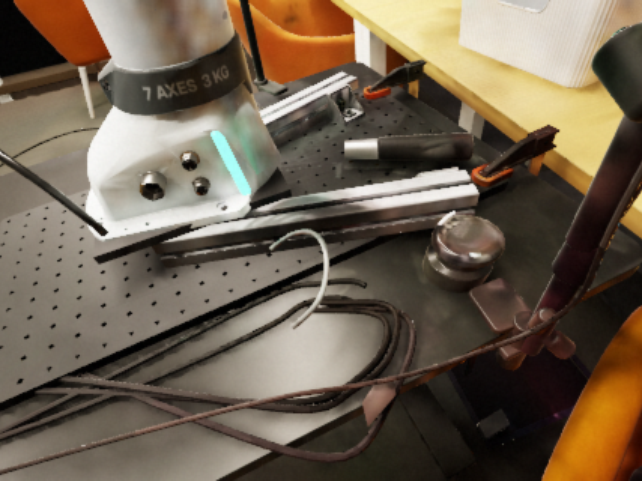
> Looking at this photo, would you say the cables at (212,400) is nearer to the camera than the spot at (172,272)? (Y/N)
Y
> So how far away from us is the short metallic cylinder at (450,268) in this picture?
Around 331 millimetres
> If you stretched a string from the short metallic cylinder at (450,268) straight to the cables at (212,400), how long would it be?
Around 231 millimetres
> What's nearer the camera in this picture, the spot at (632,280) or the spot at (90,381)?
The spot at (90,381)
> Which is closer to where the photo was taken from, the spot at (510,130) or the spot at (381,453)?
The spot at (510,130)
